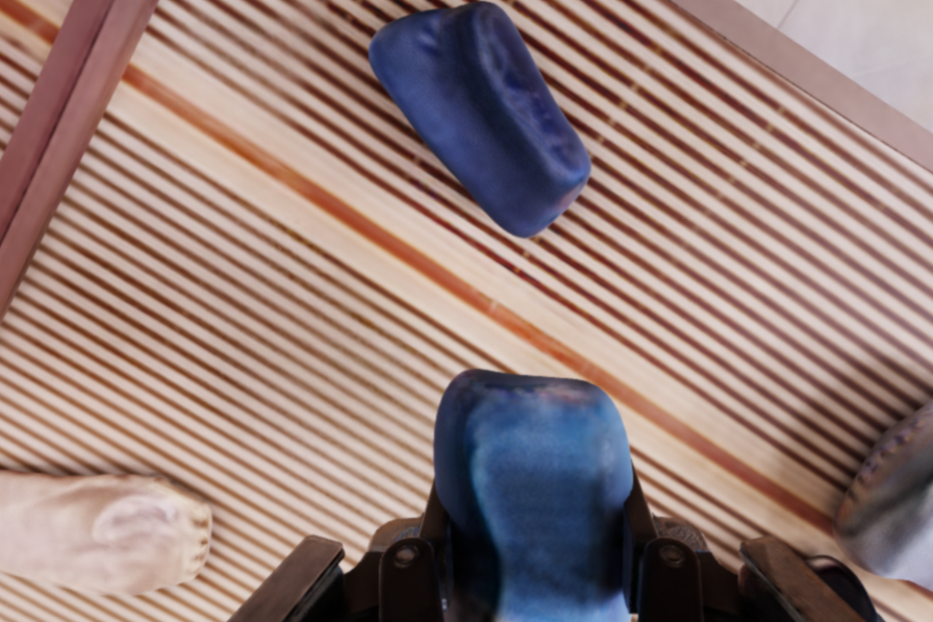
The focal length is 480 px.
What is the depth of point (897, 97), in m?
0.633
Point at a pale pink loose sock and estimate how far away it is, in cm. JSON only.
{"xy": [158, 524], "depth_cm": 21.9}
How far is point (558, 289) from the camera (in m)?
0.210
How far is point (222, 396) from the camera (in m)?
0.221
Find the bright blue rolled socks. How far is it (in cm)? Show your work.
Location: (500, 437)
Edges: (450, 523), (623, 523)
Span in pixels = 623 − 450 = 173 px
Real span ≈ 4.3 cm
Depth = focal length × real span ÷ span in pixels = 480 × 4.3 ÷ 173 = 11.9 cm
